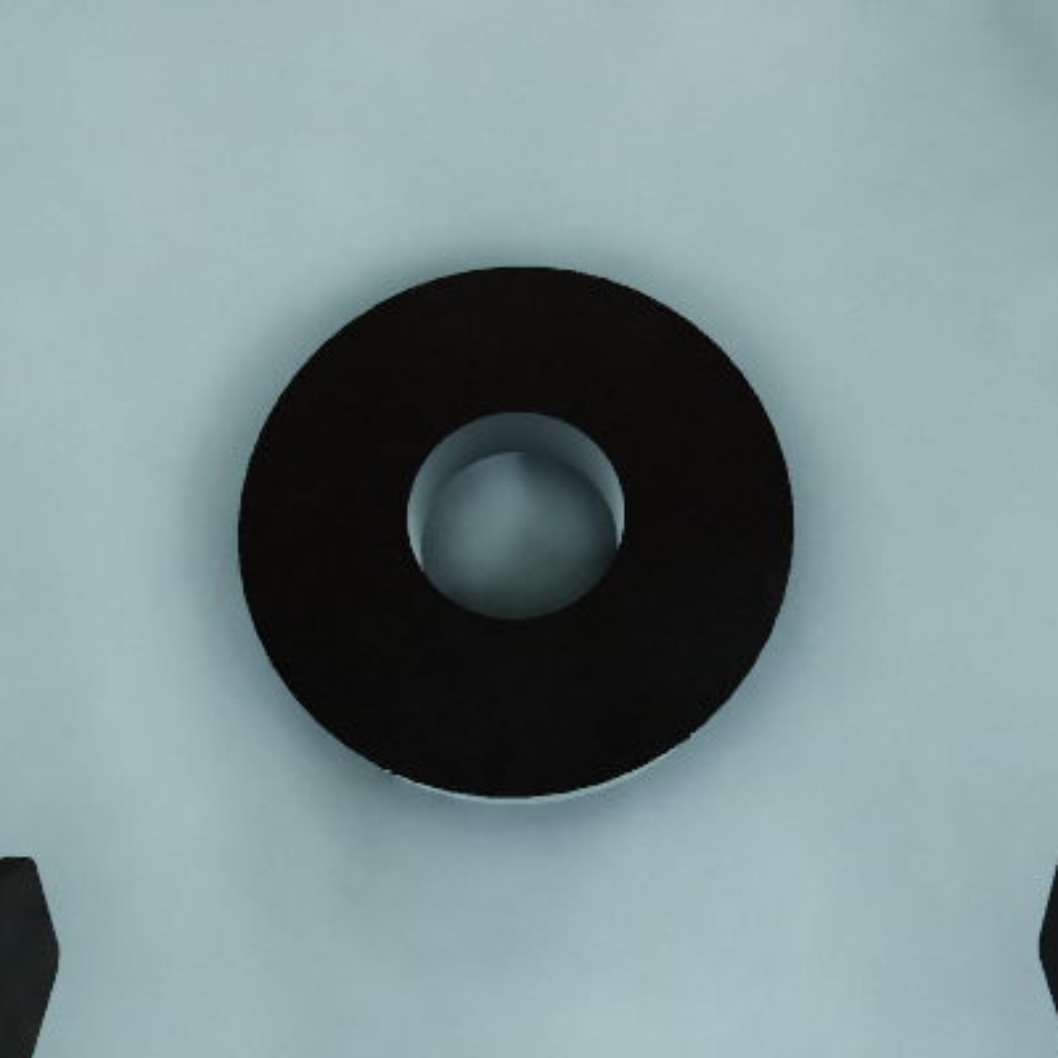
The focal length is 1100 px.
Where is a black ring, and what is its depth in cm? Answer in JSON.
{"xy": [633, 638], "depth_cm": 15.5}
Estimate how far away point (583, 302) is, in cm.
17.1
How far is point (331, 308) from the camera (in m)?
0.190
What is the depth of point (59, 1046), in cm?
15.6
